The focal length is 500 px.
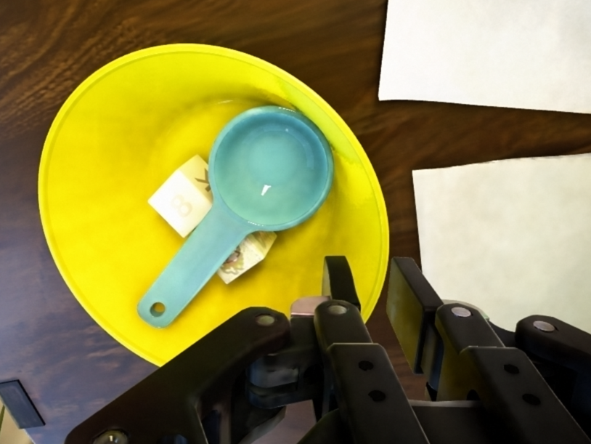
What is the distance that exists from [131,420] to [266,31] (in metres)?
0.219

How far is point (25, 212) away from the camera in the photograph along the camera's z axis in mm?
339

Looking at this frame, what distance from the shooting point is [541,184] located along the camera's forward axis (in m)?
0.256

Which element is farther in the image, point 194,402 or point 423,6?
point 423,6

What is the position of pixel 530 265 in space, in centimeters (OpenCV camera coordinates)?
(12.8, 2.4, 27.5)

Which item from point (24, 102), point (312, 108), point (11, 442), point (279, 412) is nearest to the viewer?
point (279, 412)

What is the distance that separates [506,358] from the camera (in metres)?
0.101

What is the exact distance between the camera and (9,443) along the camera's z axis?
79.4cm

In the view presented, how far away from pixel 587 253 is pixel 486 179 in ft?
0.221

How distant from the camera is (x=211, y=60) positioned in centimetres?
21.1

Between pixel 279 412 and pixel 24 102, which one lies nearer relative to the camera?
pixel 279 412

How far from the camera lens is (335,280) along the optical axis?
5.87 inches

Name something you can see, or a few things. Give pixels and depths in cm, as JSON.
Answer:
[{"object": "teal measuring scoop", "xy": [293, 166], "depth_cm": 27.4}]

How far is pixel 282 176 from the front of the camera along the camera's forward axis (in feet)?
0.905

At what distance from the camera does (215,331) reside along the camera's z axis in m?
0.113

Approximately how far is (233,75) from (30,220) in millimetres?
202

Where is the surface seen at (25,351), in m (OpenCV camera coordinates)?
(-0.215, 0.103, 0.393)

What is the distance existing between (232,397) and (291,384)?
0.015 metres
